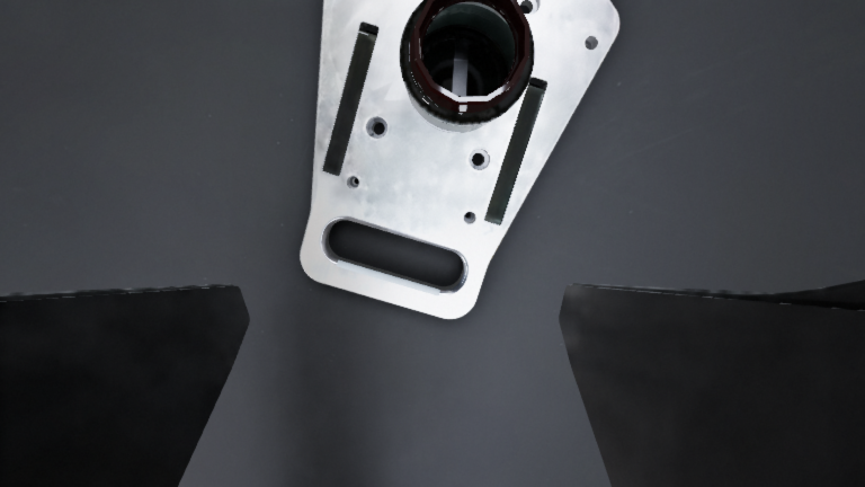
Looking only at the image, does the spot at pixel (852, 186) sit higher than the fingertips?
Yes.
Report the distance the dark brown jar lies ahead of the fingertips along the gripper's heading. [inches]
9.0 inches ahead.
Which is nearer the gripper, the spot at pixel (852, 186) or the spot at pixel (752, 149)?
Closest is the spot at pixel (752, 149).
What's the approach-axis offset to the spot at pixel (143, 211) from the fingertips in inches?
8.0 inches forward.
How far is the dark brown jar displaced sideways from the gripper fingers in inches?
0.8 inches right, roughly.
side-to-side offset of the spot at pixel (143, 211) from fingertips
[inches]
My estimate is 7.7 inches left.
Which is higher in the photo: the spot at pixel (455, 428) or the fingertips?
In the photo, the fingertips appear higher than the spot at pixel (455, 428).
